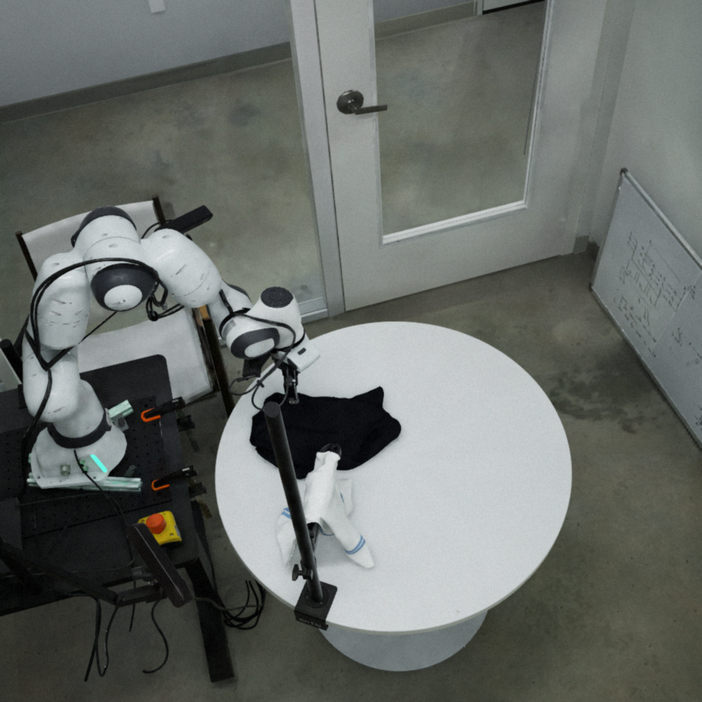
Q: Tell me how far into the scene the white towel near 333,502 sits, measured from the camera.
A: 2.04 m, roughly.
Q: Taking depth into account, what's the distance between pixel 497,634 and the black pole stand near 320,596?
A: 0.90 m or so.
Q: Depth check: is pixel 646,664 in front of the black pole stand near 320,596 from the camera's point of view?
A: nope
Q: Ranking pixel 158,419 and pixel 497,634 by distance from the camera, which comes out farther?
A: Pixel 497,634 is farther.
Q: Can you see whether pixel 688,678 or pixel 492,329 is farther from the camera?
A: Pixel 492,329 lies farther out.
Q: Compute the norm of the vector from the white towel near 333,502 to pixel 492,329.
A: ~1.61 m
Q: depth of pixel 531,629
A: Close to 2.77 m.
